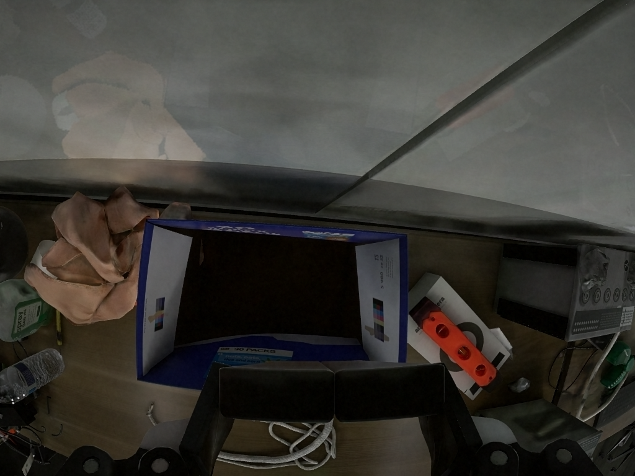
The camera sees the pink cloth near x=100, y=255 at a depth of 36.6 centimetres.
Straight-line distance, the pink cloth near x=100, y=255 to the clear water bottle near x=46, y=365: 29.2 centimetres.
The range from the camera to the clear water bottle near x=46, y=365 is 38.8 centimetres.
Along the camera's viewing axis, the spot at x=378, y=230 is 50.2 centimetres out.
